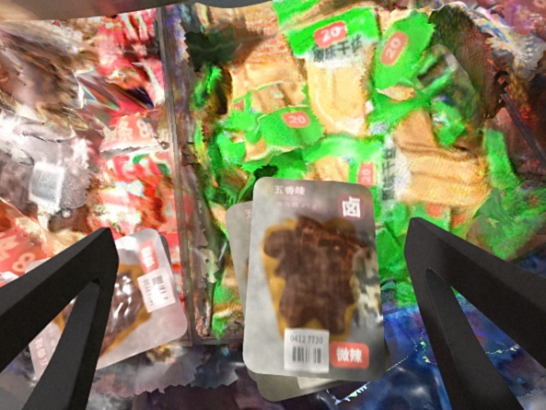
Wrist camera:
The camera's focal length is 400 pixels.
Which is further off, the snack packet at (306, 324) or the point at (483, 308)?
The snack packet at (306, 324) is further away.

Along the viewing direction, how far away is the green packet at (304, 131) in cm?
29.2 cm from the camera.

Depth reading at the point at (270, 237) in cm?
The camera is 24.2 cm from the point at (270, 237).

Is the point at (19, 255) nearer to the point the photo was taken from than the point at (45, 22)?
no

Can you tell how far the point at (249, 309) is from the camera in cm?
Estimated at 22.9 cm.

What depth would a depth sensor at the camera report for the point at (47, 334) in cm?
I'd say 27.7 cm.

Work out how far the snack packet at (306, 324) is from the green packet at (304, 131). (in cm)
Around 13.5 cm.

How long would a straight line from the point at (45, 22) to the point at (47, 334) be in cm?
That's roughly 21.1 cm.

